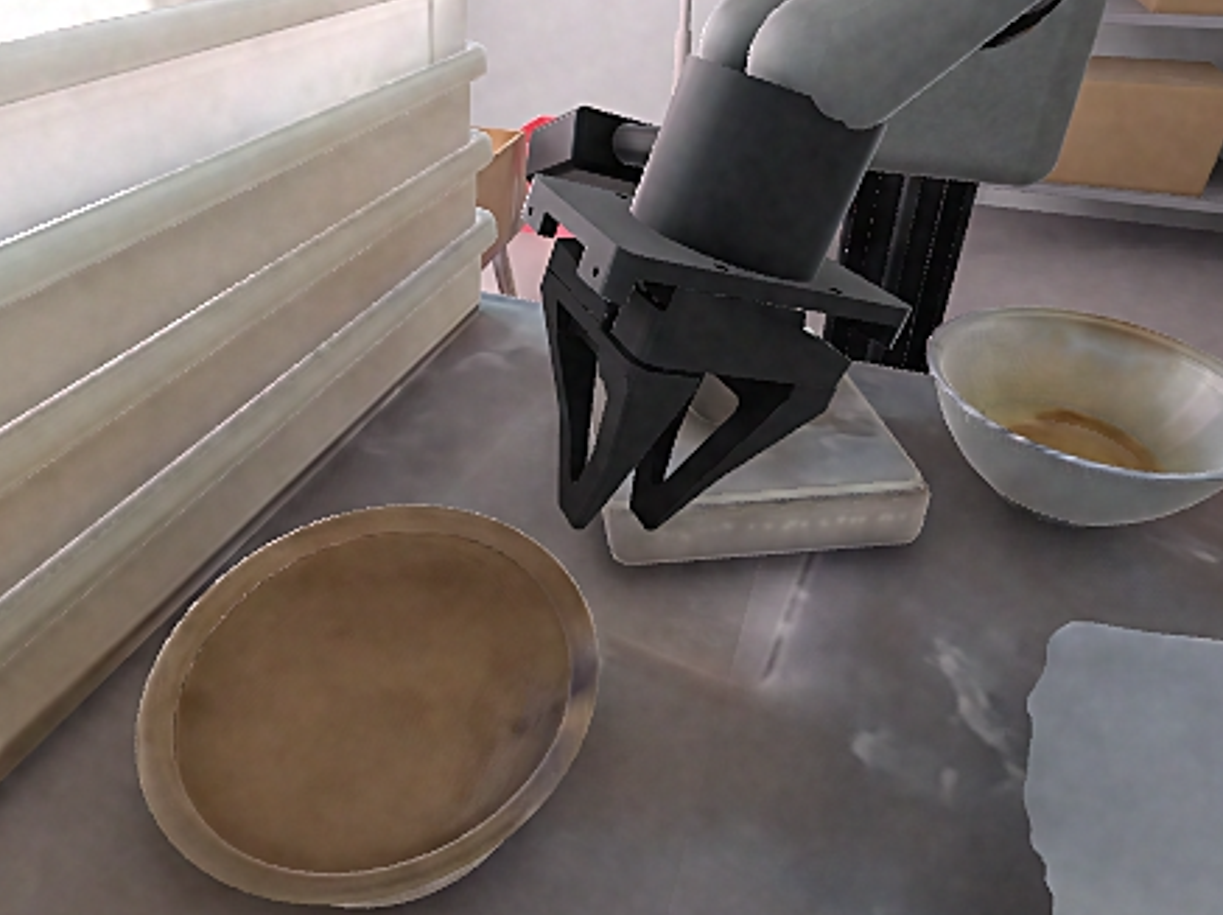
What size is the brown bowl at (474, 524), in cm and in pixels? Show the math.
True size: about 14.9 cm
Edges: (193, 862), (542, 546)
Size in the image = sqrt((542 - 193)^2 + (862 - 546)^2) = 471 px
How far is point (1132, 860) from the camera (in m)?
0.20
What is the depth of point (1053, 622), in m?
0.36
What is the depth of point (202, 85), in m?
0.32
